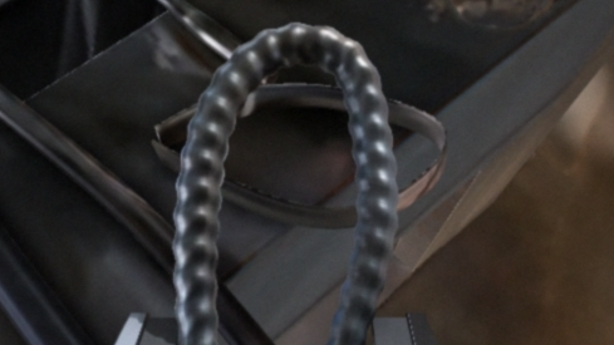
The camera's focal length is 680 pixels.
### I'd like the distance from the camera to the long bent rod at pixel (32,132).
Approximately 355 millimeters

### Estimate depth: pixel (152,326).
Approximately 144 millimeters

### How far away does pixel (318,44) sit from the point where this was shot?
Approximately 160 millimeters

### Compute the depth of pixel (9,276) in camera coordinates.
Approximately 316 millimeters

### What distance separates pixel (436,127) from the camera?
Approximately 349 millimeters

